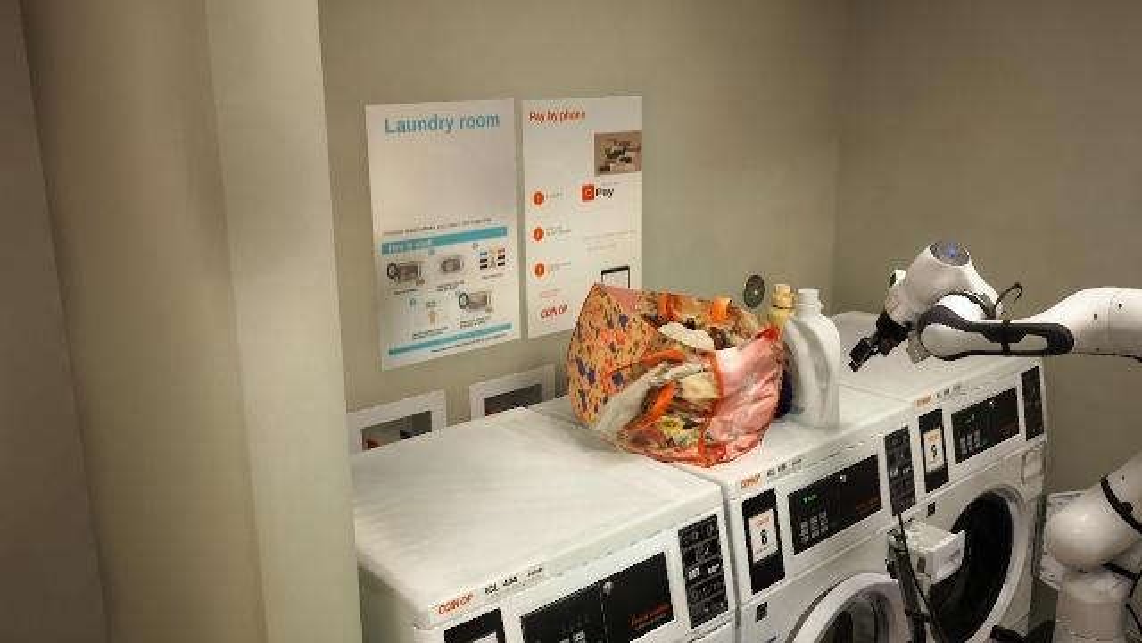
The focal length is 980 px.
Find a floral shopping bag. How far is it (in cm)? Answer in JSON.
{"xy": [744, 367], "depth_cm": 198.9}
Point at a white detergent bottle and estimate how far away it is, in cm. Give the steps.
Pixel: (810, 372)
Endpoints: (810, 305), (810, 426)
Apparent span = 426 - 305 = 121 px
True span ≈ 27.2 cm
Distance = focal length * true span / apparent span = 980 * 27.2 / 121 = 220.3 cm
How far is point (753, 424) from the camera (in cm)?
208.5
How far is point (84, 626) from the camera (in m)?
1.946
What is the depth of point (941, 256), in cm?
175.9
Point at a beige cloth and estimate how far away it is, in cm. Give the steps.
Pixel: (643, 390)
Endpoints: (590, 430), (685, 360)
Apparent span = sqrt((685 - 590)^2 + (430 - 360)^2) = 118 px
True span ≈ 25.0 cm
Distance = focal length * true span / apparent span = 980 * 25.0 / 118 = 207.6 cm
